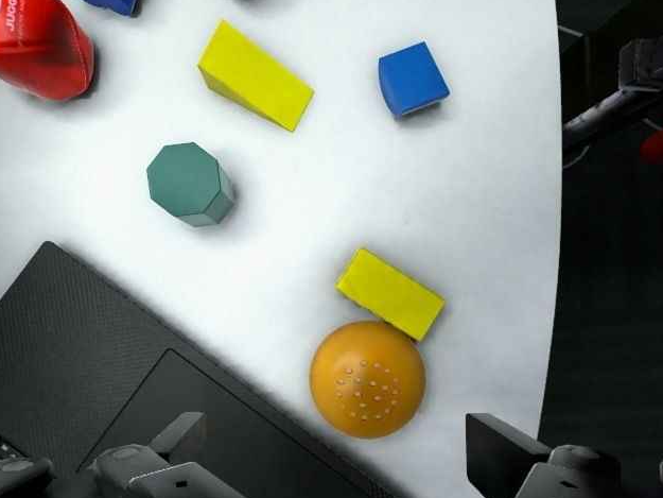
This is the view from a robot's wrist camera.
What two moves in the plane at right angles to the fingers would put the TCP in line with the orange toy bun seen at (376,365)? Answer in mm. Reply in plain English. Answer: The offset is 32 millimeters right and 11 millimeters up.
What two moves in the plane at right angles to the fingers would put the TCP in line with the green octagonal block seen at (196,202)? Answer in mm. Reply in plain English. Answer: The offset is 66 millimeters left and 99 millimeters up.
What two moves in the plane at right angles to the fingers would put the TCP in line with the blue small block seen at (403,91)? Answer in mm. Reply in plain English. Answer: The offset is 48 millimeters right and 169 millimeters up.
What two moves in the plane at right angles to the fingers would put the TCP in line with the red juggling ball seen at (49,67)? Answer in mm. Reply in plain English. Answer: The offset is 146 millimeters left and 173 millimeters up.
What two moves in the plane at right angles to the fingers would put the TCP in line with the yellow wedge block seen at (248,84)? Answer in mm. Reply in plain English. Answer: The offset is 42 millimeters left and 175 millimeters up.
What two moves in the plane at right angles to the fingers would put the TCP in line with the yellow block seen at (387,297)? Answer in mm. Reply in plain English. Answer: The offset is 40 millimeters right and 50 millimeters up.
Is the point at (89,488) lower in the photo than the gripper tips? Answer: Yes.
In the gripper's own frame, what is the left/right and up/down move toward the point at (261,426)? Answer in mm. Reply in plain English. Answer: The sideways and vertical offset from the gripper's axis to the point at (261,426) is 34 millimeters left and 25 millimeters down.
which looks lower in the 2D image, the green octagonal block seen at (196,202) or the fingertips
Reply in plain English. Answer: In the 2D image, the fingertips appear lower than the green octagonal block seen at (196,202).
